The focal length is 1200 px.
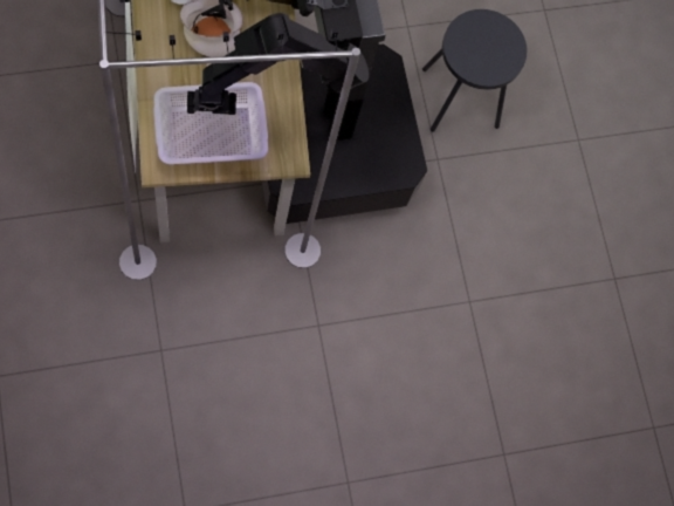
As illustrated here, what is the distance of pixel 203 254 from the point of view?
4603 mm

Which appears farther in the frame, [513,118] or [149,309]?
[513,118]

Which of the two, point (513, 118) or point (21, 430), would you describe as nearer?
point (21, 430)

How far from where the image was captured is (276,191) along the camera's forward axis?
444.8 centimetres

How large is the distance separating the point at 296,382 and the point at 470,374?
0.67m

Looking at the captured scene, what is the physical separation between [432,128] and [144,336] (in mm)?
1420

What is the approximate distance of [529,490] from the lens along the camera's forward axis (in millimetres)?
4467

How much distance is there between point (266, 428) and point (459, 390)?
29.39 inches

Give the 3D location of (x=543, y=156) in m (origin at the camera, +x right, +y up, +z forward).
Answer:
(0.841, 0.393, 4.883)

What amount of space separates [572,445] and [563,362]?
0.32 meters

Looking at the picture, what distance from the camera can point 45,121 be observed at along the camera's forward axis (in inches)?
184.87

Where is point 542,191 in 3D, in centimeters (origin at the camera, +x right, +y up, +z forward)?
(82.8, 24.8, 483.5)

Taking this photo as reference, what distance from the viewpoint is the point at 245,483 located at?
4.36 m

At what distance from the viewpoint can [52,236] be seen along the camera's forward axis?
4560 mm

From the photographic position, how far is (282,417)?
14.594 feet

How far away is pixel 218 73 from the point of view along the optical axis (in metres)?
3.40

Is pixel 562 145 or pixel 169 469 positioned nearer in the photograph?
pixel 169 469
